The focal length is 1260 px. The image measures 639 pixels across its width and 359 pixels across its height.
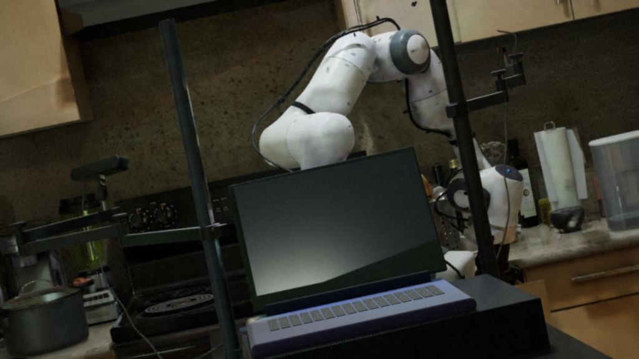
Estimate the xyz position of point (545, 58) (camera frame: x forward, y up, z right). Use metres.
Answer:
(3.833, 0.366, 0.686)

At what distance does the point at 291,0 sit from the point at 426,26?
0.482 m

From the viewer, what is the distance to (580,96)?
384.3 cm

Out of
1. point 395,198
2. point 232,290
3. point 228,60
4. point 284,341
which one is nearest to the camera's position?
point 284,341

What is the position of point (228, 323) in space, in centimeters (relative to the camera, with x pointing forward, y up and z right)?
(239.7, -27.4, -17.2)

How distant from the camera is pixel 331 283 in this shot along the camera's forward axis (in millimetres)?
2286

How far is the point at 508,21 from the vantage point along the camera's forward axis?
351.2 centimetres

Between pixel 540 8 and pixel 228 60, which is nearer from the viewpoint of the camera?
pixel 540 8

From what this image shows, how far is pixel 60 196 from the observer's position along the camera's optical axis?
3.790m

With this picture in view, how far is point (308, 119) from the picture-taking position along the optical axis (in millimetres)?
2680

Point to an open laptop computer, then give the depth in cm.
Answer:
[347,270], 229.5 cm

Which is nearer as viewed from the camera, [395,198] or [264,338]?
[264,338]

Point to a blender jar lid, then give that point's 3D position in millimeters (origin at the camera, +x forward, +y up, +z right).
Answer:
(69, 203), at (3630, -69, -718)

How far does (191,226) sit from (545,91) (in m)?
1.145

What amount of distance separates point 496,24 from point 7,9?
1.349 metres

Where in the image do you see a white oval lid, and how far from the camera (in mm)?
(625,136), 3345 mm

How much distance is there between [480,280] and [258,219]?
42.6cm

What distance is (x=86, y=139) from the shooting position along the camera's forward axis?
3.785 meters

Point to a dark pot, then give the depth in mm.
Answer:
(27, 328), 3260 mm

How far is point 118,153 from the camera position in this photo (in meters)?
3.791

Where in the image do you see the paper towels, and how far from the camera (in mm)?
(556, 149), 3581 mm

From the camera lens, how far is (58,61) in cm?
347.4
